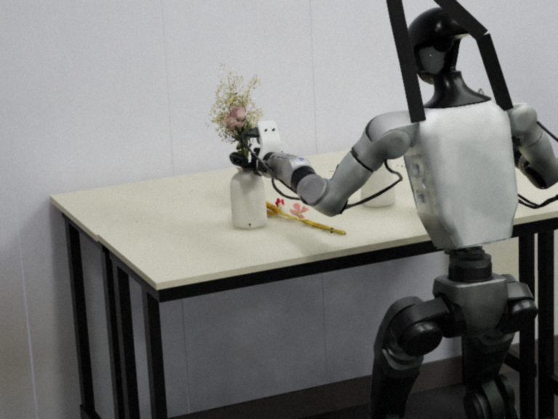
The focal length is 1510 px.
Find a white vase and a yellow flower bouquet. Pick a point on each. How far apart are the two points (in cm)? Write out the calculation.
White vase: pixel (240, 185), depth ≈ 334.0 cm
Yellow flower bouquet: pixel (302, 220), depth ≈ 338.3 cm
Difference across the image ≈ 15.8 cm
Depth difference = 338.3 - 334.0 = 4.3 cm
Total distance = sqrt(difference across the image^2 + depth difference^2) = sqrt(15.8^2 + 4.3^2) = 16.4 cm
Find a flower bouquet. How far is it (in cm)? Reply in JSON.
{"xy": [230, 118], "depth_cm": 333.8}
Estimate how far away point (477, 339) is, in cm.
321.0
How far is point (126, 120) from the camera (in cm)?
378.9
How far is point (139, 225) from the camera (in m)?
3.45
